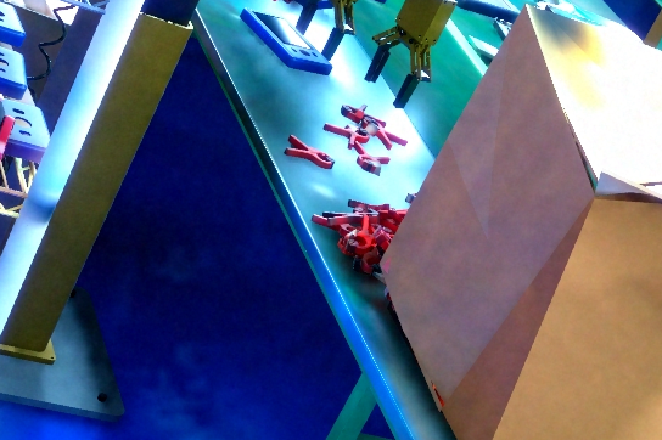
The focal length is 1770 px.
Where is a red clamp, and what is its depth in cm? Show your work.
Pixel: (324, 163)
Edges: (294, 146), (334, 161)
Size in the image = √((334 − 294)² + (161 − 146)²) = 43 px
Physical size ≈ 7.6 cm
Depth = focal length × physical size ÷ size in the image = 1770 × 7.6 ÷ 43 = 312.8 cm
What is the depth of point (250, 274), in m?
4.109
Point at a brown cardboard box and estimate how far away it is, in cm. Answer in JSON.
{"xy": [571, 393], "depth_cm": 231.3}
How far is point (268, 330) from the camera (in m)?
3.917
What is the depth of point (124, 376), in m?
3.470
